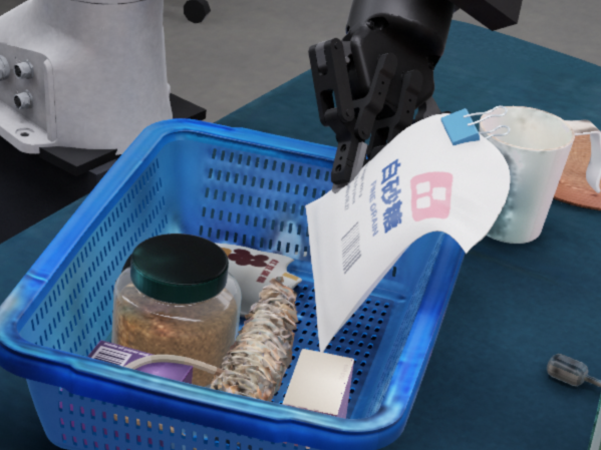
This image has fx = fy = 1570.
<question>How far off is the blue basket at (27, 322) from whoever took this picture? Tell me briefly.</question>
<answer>Its depth is about 1023 mm.</answer>
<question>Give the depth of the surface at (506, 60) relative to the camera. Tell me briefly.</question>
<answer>Depth: 1686 mm.</answer>
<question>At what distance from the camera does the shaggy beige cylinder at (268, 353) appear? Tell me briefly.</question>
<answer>Roughly 1103 mm.</answer>
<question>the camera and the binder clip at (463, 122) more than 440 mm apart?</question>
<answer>yes</answer>
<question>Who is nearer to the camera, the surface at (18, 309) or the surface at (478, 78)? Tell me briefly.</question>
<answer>That's the surface at (18, 309).</answer>
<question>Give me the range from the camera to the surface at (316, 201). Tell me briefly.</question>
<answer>The camera is 1155 mm from the surface at (316, 201).</answer>
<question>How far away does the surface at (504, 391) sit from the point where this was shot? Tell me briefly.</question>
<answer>That's 1166 mm.</answer>
